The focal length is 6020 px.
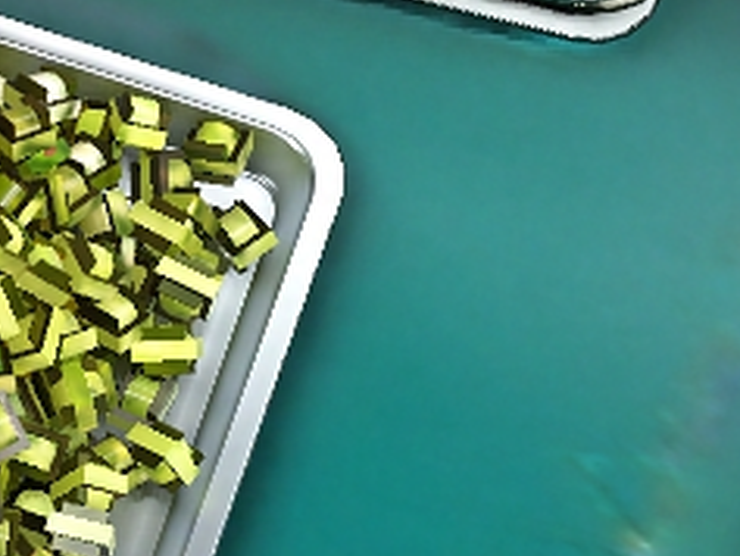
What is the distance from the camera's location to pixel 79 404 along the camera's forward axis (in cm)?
224.8

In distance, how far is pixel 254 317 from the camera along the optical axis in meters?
2.31

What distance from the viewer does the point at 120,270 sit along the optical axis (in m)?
2.27

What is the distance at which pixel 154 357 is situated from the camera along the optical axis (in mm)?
2274

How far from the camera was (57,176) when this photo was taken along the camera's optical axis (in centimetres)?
228.1

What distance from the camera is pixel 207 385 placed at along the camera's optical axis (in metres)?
2.30

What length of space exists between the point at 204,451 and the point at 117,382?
0.05 meters

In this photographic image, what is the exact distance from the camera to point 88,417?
2259 millimetres

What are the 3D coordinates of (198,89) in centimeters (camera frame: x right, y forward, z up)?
(-6.7, 234.3, 7.4)

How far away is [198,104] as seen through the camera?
2340 mm

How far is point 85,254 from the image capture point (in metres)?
2.27

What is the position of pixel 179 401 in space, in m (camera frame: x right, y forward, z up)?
(-0.073, 2.298, -0.047)

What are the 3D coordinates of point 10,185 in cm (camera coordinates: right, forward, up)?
(-13.5, 226.8, 3.5)
